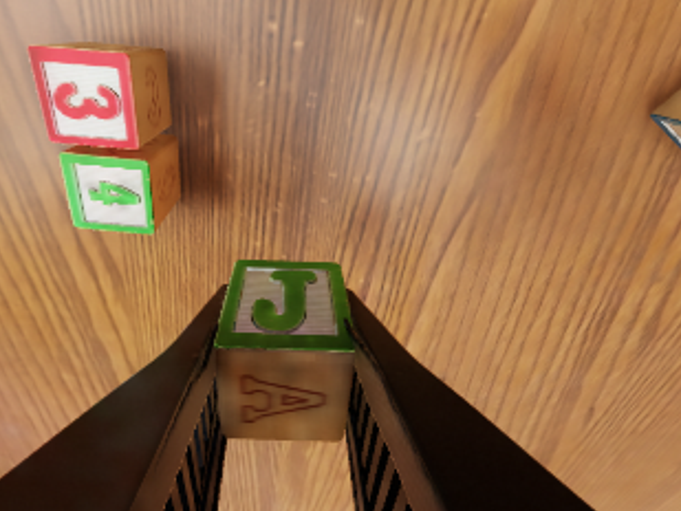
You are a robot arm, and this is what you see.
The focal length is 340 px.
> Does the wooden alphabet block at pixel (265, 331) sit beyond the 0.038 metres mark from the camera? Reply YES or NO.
YES
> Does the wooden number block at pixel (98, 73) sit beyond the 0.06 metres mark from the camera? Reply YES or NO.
YES
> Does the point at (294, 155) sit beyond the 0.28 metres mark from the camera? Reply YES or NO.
NO
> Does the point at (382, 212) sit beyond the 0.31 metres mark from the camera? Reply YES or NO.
NO
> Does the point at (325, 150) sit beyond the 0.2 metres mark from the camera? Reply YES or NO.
NO
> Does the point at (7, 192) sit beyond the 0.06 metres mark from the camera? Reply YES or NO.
YES
